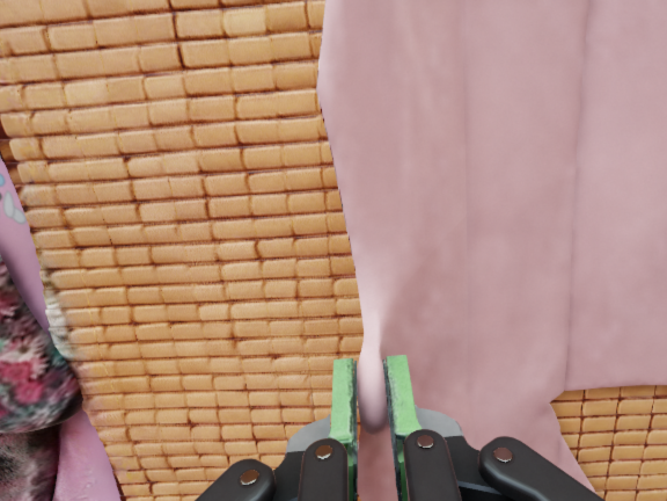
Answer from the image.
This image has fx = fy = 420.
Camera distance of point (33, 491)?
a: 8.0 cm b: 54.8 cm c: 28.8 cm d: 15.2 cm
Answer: b
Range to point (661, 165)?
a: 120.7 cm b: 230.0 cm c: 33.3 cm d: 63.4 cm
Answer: c
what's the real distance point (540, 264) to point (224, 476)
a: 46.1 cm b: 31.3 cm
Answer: b
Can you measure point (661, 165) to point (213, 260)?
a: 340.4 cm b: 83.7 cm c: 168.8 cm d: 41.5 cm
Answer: d
